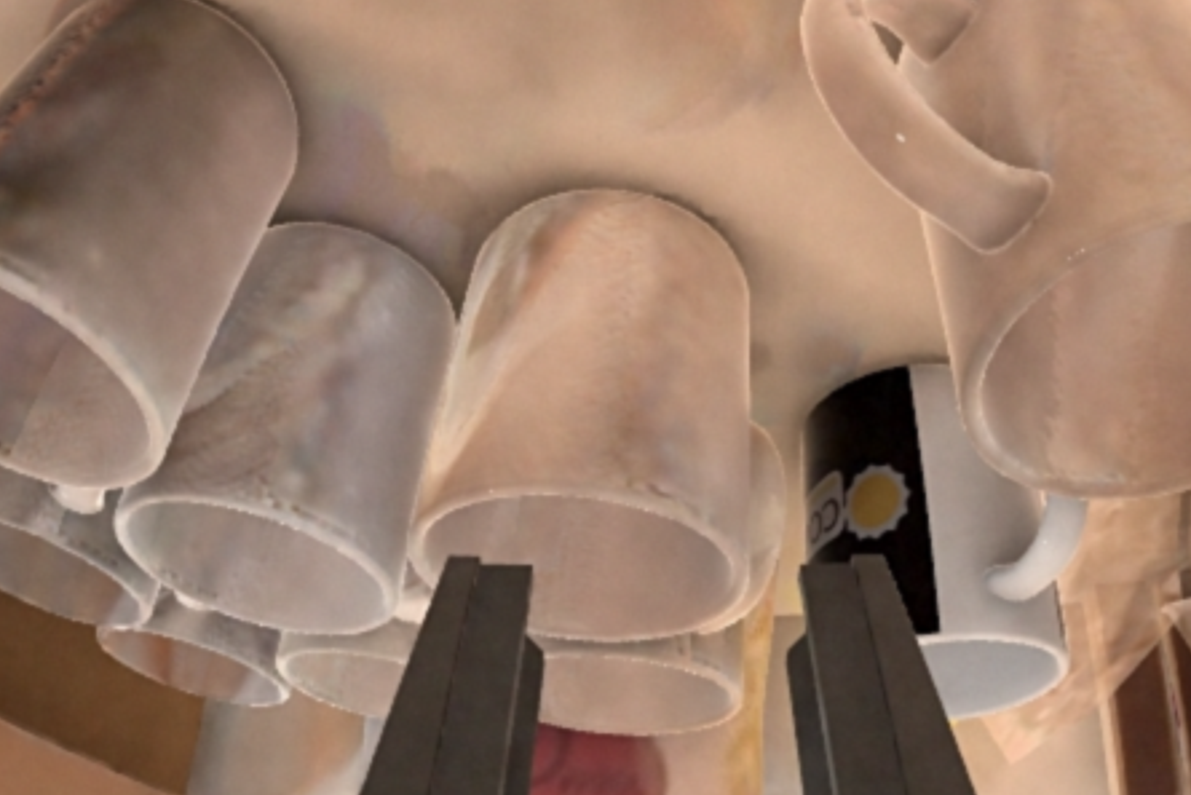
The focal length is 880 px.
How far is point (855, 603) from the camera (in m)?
0.115
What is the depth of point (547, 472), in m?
0.171
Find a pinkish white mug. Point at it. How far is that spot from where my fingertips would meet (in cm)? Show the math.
Where the fingertips would meet: pixel (665, 616), depth ~ 12.8 cm
Pinkish white mug: pixel (630, 499), depth ~ 17.1 cm
Ahead = object depth - fingertip depth = 17.1 - 12.8 = 4.3 cm
Right of the fingertips ~ -0.7 cm
Down from the fingertips ~ -1.5 cm
Straight-line distance = sqrt(ahead**2 + right**2 + down**2) = sqrt(4.3**2 + (-0.7)**2 + (-1.5)**2) = 4.6 cm
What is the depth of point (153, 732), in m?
0.383
